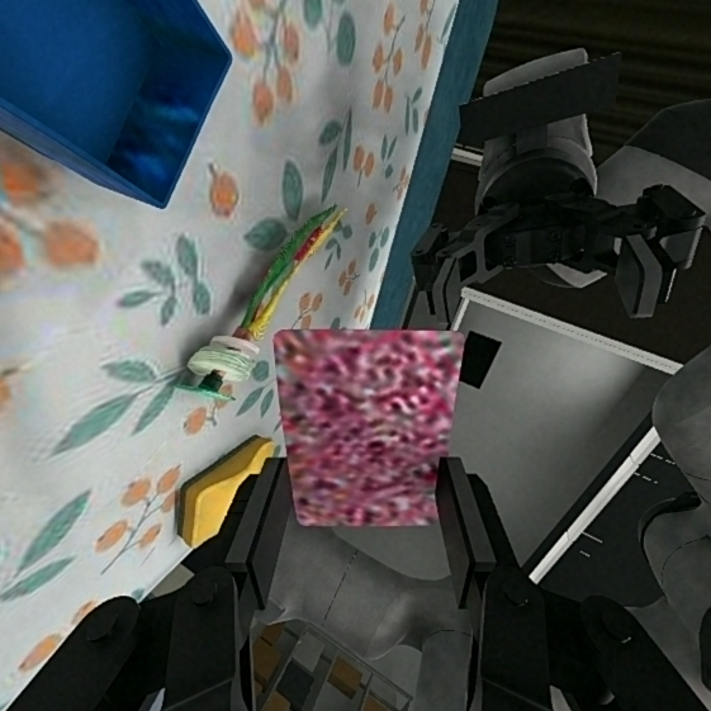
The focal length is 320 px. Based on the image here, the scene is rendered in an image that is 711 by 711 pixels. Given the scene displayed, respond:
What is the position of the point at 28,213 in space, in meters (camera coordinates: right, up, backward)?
(-0.125, 0.055, -0.129)

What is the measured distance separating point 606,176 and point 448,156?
390 mm

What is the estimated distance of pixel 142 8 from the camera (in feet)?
0.367

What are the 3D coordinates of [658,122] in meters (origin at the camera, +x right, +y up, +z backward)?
(0.254, 0.195, -0.253)

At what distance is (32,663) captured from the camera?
0.218 meters

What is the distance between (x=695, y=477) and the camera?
0.982ft

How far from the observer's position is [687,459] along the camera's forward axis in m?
0.295

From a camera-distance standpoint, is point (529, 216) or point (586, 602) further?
point (529, 216)

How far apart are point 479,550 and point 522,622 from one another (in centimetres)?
1.6

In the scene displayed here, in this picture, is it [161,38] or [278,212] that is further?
[278,212]

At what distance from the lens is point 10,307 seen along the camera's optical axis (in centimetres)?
13.6

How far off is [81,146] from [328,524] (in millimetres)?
167

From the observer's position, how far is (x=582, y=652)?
0.065 m

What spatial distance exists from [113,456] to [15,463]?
5.0cm

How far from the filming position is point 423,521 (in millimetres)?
127

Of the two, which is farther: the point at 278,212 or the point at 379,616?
the point at 379,616

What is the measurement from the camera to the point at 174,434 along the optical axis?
24.8 cm
